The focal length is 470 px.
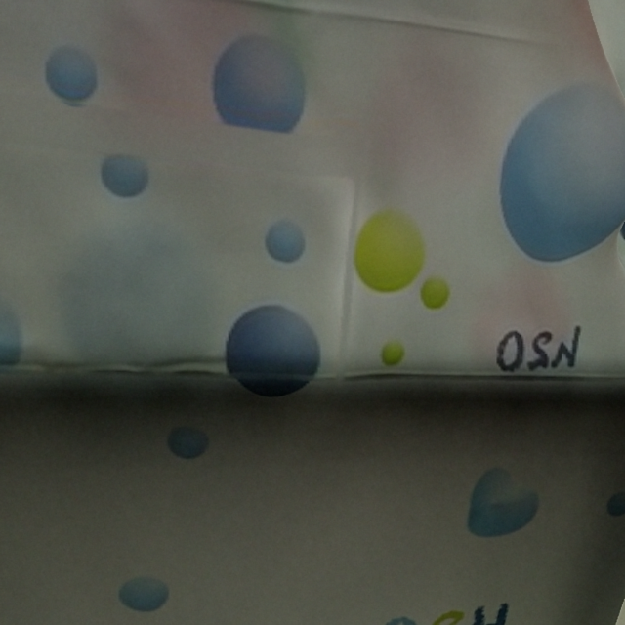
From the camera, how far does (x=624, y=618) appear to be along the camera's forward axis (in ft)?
3.569
